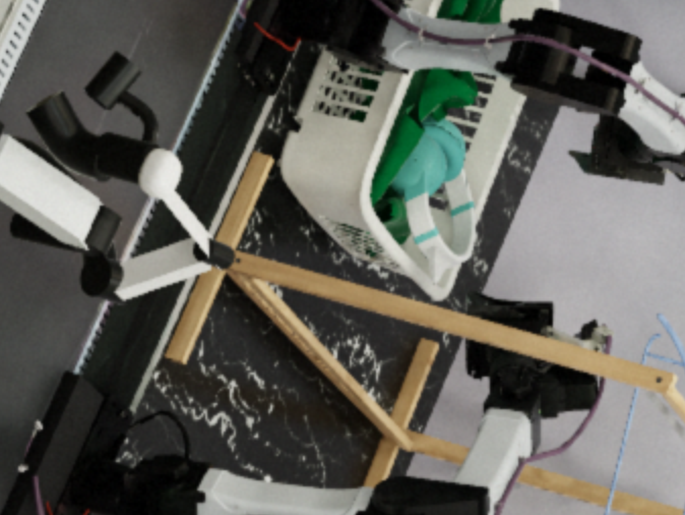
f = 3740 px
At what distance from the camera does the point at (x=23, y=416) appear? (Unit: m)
4.10 m

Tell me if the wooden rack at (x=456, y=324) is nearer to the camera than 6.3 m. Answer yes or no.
yes

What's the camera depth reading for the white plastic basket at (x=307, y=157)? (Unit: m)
4.42 m

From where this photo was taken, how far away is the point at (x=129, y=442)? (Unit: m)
4.32 m

